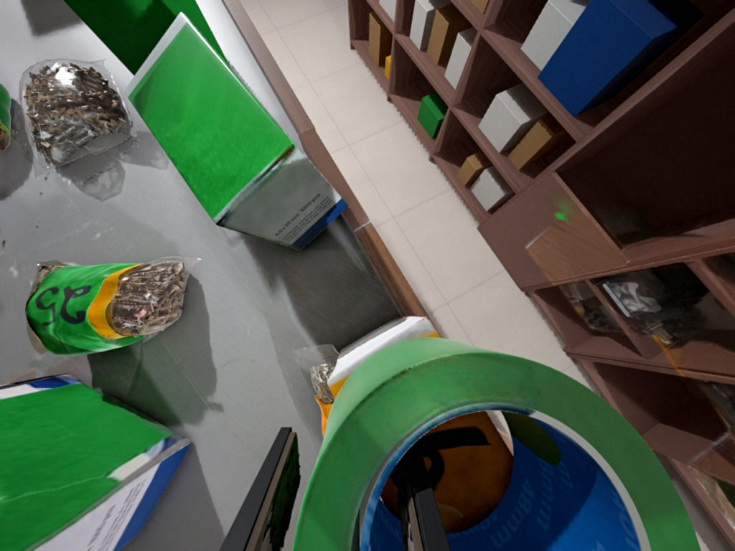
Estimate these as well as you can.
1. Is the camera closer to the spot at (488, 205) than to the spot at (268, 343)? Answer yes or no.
No
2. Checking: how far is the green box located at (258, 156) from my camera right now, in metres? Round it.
About 0.12 m from the camera.
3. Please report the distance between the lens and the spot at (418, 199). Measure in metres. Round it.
Looks like 1.35 m.
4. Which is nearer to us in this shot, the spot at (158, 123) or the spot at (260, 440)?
The spot at (158, 123) is the nearer one.
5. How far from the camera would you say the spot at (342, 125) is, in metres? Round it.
1.46 m, roughly.
